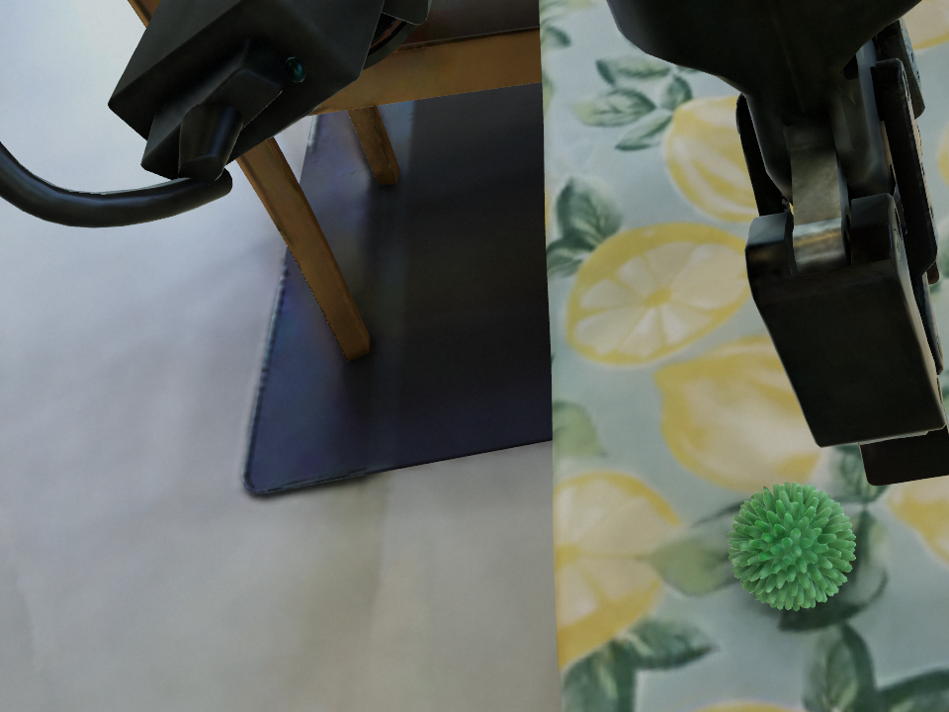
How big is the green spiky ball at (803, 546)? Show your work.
Real size ~ 3.7 cm
Opposite edges: (731, 546), (855, 546)
Apparent size = 855 - 731 = 124 px
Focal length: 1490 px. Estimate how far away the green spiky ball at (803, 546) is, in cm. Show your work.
Distance = focal length * real size / apparent size = 1490 * 3.7 / 124 = 44.5 cm
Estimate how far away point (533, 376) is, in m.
1.605
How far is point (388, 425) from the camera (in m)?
1.617
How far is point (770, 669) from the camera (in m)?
0.451
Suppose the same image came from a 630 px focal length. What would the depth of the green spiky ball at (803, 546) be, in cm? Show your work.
Distance = focal length * real size / apparent size = 630 * 3.7 / 124 = 18.8 cm
